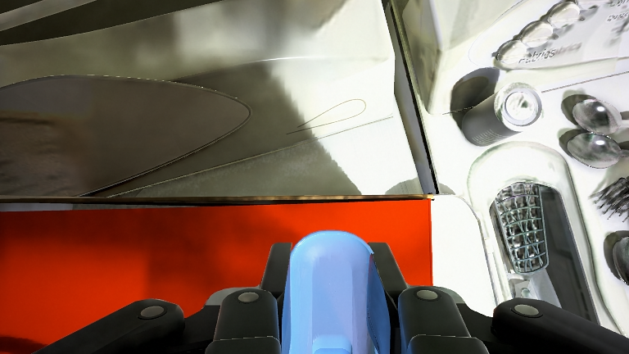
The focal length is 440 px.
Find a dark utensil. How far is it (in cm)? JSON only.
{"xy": [625, 182], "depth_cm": 45.1}
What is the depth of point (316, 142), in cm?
46.1
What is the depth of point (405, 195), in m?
0.187
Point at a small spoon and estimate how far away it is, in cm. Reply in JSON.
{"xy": [590, 146], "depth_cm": 45.2}
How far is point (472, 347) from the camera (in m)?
0.066
